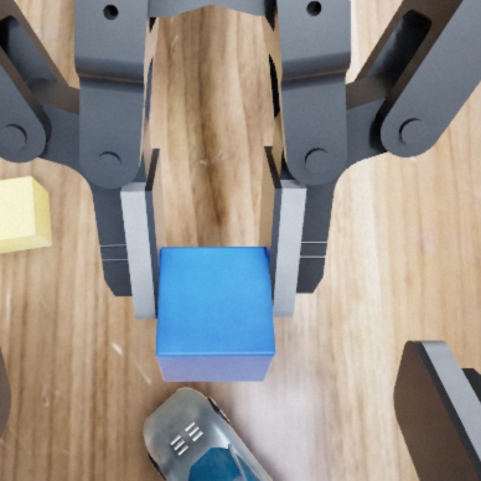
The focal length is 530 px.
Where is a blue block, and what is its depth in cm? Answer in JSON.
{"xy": [226, 325], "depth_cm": 11.3}
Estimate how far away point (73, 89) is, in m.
0.117
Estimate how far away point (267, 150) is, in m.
0.127
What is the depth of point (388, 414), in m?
0.221
